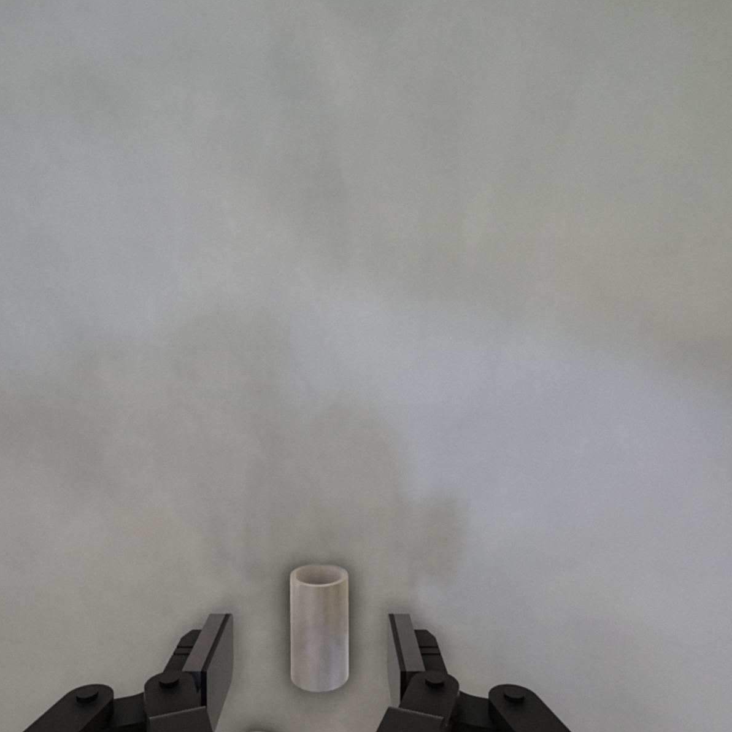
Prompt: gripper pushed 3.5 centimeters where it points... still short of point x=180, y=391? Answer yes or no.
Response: No

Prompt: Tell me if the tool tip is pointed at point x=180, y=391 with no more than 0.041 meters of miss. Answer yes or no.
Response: No

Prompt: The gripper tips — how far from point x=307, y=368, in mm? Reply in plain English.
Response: From the end effector fingertips to point x=307, y=368 it is 89 millimeters.

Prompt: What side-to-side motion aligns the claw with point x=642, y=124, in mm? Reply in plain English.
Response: For the fingers to line up with point x=642, y=124, the hand should shift 110 millimeters to the right.

